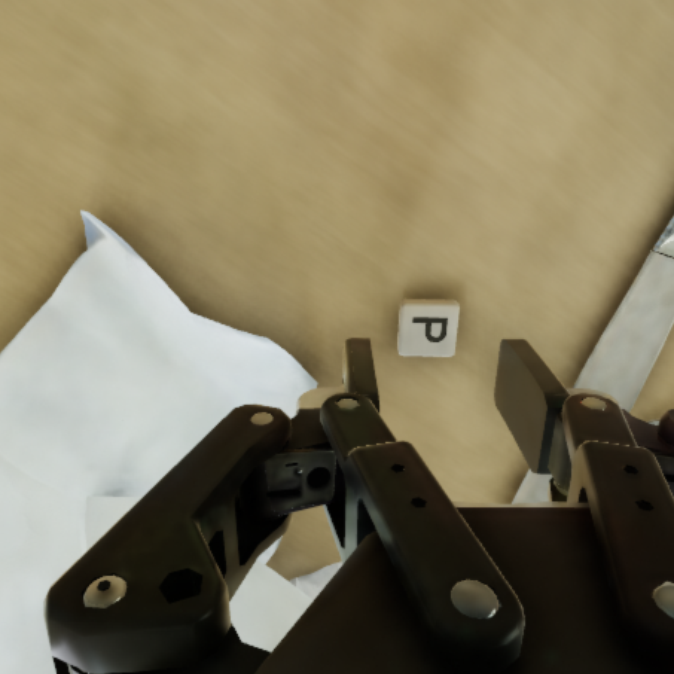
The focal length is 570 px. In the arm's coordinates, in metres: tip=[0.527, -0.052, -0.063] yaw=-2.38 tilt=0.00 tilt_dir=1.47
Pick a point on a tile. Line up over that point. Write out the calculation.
Tile: at (424, 320)
Where the gripper would land: (423, 344)
Gap right in the image ≈ -0.001 m
Gap up in the image ≈ 0.008 m
Image right, in the arm's axes = (cos(yaw), sin(yaw)) = (cos(-2.38), sin(-2.38)) = (-0.724, -0.690)
Image up, in the arm's axes = (-sin(yaw), cos(yaw)) = (0.690, -0.724)
Move = gap right * image right + gap up * image up = -0.001 * (-0.724, -0.690) + 0.008 * (0.690, -0.724) = (0.006, -0.005) m
New position = tip + move = (0.527, -0.052) + (0.006, -0.005) = (0.533, -0.057) m
Distance to move = sqrt(0.006^2 + (-0.005)^2) = 0.008 m
Lined up before moving (within 0.02 m)? 0.008 < 0.02, so yes
